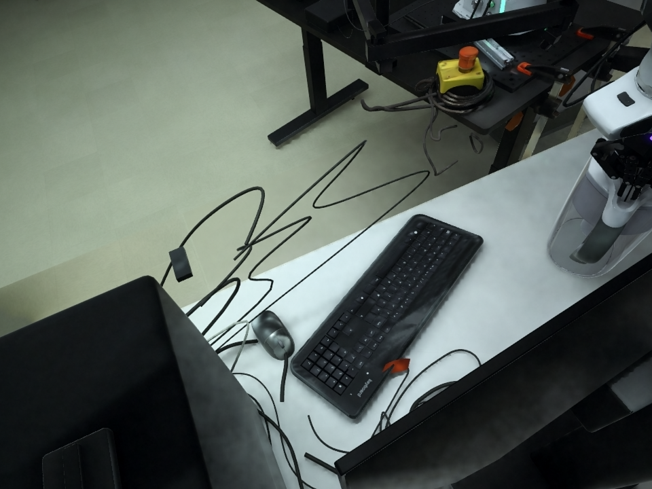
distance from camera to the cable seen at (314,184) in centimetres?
About 49.0 cm.
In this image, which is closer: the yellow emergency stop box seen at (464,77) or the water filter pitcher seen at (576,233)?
The water filter pitcher.
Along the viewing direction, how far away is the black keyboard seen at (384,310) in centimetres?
About 85.3 cm.
